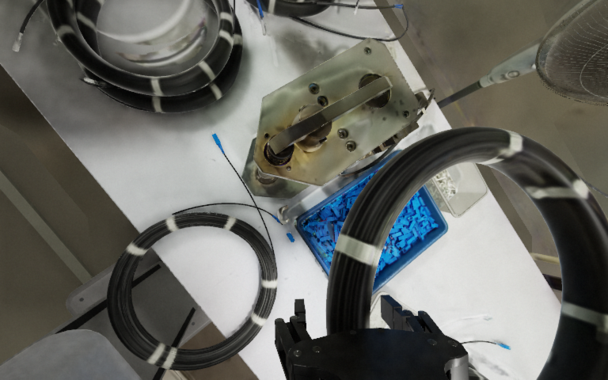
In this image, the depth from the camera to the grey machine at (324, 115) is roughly 24.1 centimeters.
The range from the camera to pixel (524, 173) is 21.0 centimeters.
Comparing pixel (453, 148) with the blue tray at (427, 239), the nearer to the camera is pixel (453, 148).
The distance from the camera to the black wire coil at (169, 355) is 41.0 centimeters.
